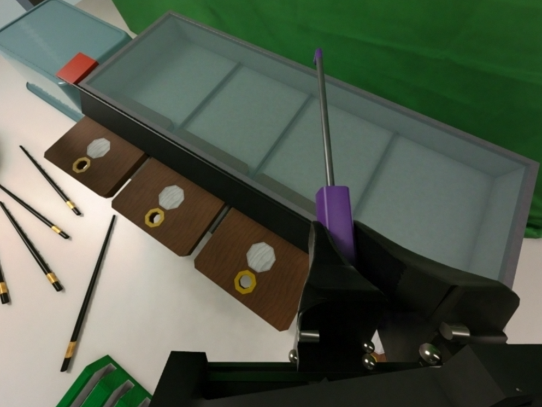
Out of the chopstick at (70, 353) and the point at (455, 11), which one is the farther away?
chopstick at (70, 353)
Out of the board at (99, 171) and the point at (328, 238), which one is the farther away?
board at (99, 171)
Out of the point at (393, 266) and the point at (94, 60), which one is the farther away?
point at (94, 60)
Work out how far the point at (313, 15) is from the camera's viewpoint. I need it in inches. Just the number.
10.0
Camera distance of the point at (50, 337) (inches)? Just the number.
11.0
